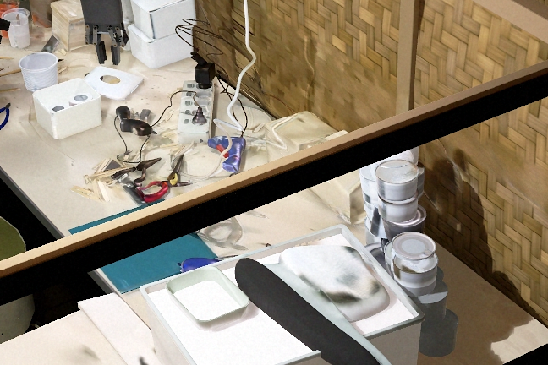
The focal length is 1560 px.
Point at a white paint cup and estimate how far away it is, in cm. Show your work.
Position in the image: (22, 35)
Endpoints: (15, 8), (16, 48)
Apparent span = √((16 − 15)² + (48 − 8)²) = 40 px
Actual span ≈ 10.3 cm
Distance = focal length × actual span ÷ apparent span = 1560 × 10.3 ÷ 40 = 401.7 cm
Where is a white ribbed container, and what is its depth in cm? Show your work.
Position in the image: (35, 65)
Endpoints: (22, 76), (56, 64)
Apparent span = √((56 − 22)² + (76 − 64)²) = 36 px
Actual span ≈ 8.6 cm
Distance = focal length × actual span ÷ apparent span = 1560 × 8.6 ÷ 36 = 372.7 cm
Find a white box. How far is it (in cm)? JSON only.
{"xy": [164, 56], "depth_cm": 389.8}
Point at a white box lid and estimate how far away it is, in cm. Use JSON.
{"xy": [118, 91], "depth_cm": 377.9}
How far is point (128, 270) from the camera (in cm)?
317.3
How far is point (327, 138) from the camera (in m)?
3.356
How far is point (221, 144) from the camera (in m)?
3.538
